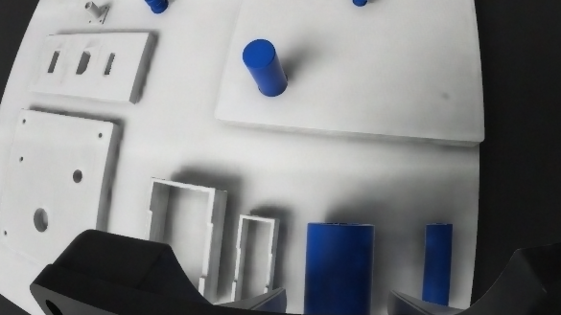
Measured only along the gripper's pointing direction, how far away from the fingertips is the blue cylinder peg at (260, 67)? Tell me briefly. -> 43 mm.
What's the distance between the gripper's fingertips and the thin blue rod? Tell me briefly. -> 51 mm in a straight line.
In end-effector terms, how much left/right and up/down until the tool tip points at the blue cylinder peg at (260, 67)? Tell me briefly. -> Approximately 36 mm to the left and 97 mm up.
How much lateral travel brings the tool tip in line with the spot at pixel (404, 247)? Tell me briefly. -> For the spot at pixel (404, 247): 36 mm to the right.
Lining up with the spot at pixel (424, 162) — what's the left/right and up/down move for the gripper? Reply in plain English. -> 48 mm to the right and 40 mm up in the end effector's frame.
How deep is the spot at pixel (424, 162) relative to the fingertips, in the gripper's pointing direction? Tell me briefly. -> Approximately 61 mm.
